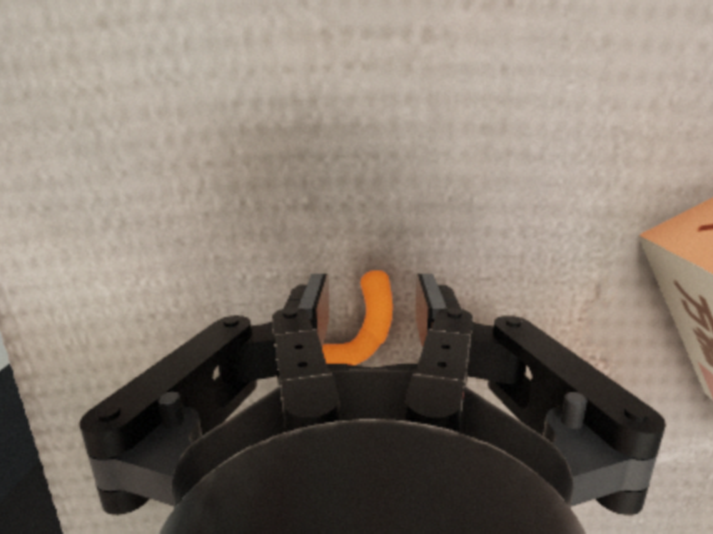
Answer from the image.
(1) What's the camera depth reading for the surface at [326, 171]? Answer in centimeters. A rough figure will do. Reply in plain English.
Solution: The surface at [326, 171] appears at a camera distance of 20 cm.
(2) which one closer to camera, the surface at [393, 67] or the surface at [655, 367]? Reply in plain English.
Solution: In the comparison between the surface at [393, 67] and the surface at [655, 367], the closer to the camera is the surface at [393, 67].
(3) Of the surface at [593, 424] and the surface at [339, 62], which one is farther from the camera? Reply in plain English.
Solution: Of the surface at [339, 62] and the surface at [593, 424], the more remote from the camera is the surface at [339, 62].
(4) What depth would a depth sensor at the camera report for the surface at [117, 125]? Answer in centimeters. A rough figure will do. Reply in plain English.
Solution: The distance between the lens and the surface at [117, 125] is 20 cm.
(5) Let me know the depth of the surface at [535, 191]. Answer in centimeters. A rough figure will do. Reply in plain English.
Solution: The distance between the lens and the surface at [535, 191] is 20 cm.
